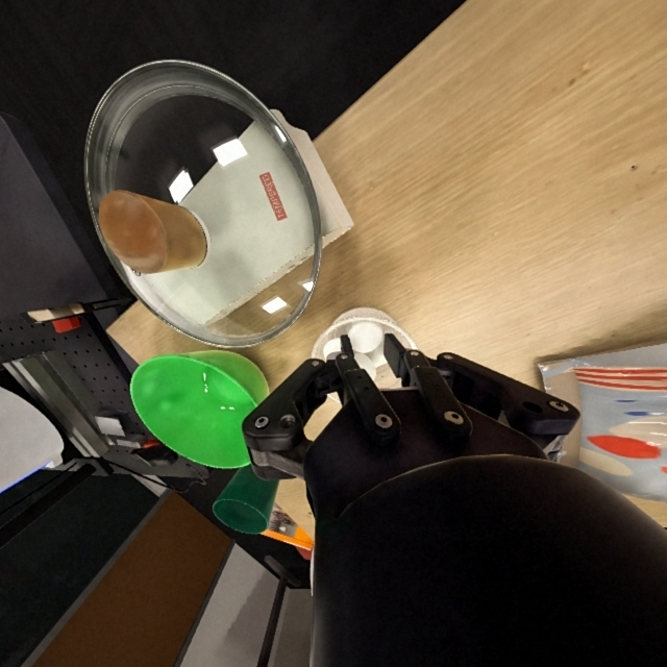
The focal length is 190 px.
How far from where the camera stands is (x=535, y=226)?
0.523 ft

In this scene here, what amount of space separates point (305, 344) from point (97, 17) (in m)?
1.487

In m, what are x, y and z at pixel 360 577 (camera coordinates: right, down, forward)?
(0.004, 0.039, 0.031)

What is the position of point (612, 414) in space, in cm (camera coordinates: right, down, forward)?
(26.4, 7.6, 18.4)

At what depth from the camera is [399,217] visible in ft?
0.561

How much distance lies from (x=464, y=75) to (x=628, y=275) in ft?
0.674

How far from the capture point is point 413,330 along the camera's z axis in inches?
8.19

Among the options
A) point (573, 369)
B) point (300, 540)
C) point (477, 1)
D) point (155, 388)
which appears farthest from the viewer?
point (300, 540)

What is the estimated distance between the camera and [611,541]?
0.026 meters

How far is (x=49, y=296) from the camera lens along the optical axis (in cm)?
29.4

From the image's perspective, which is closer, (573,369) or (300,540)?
(573,369)

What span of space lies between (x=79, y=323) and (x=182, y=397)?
0.205 m

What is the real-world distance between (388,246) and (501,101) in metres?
0.114

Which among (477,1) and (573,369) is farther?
(573,369)

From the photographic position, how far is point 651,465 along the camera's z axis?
17.7 centimetres

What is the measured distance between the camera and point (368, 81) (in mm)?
658

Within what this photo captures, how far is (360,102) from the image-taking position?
0.482ft
